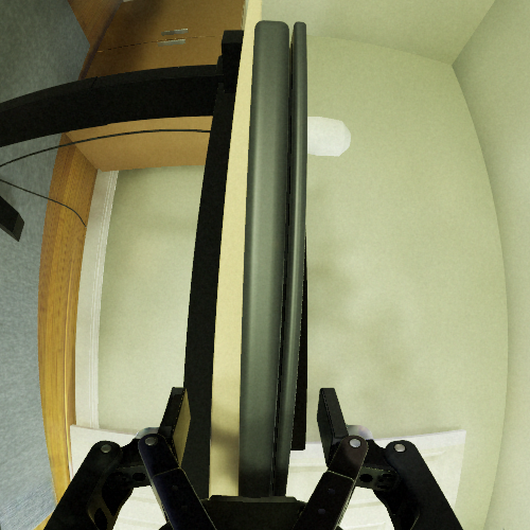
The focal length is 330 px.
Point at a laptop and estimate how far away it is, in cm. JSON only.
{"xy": [285, 82], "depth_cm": 10.5}
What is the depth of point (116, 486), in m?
0.12
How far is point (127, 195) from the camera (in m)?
1.61
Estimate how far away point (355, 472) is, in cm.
10.8
